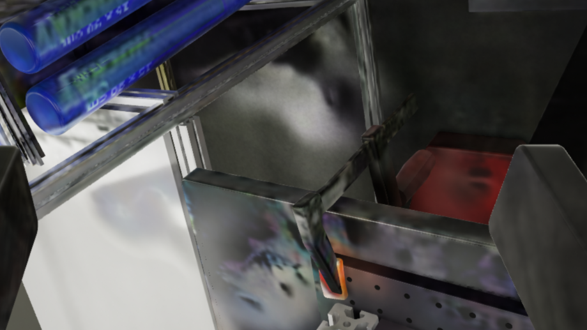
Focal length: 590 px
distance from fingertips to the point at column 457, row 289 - 39.6 cm.
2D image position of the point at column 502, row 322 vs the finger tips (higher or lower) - Lower.
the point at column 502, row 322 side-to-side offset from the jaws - Right: 19.6 cm.
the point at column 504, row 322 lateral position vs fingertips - Right: 19.7 cm.
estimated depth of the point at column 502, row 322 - 43.0 cm.
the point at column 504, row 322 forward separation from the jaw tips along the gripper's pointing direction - 16.7 cm.
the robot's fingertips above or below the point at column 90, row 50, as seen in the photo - Below.
